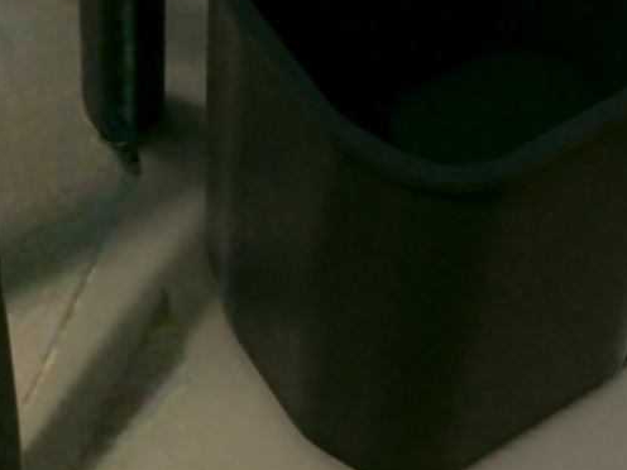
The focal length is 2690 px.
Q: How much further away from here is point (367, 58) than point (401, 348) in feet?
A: 0.8
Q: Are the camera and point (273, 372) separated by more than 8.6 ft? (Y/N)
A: N
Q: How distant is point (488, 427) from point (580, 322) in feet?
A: 0.3
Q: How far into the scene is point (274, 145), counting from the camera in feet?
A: 4.7
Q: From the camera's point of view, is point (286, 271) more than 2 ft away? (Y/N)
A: Y
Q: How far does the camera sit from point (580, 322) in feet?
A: 5.0
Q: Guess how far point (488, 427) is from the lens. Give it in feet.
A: 5.0
